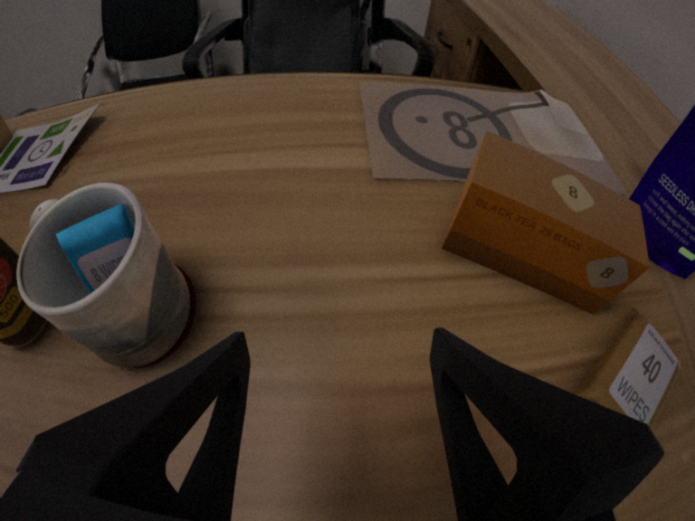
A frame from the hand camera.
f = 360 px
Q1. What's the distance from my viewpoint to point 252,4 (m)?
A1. 0.79

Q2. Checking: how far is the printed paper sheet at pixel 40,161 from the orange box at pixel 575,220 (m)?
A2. 0.56

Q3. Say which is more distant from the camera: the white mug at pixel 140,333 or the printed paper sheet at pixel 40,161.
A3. printed paper sheet

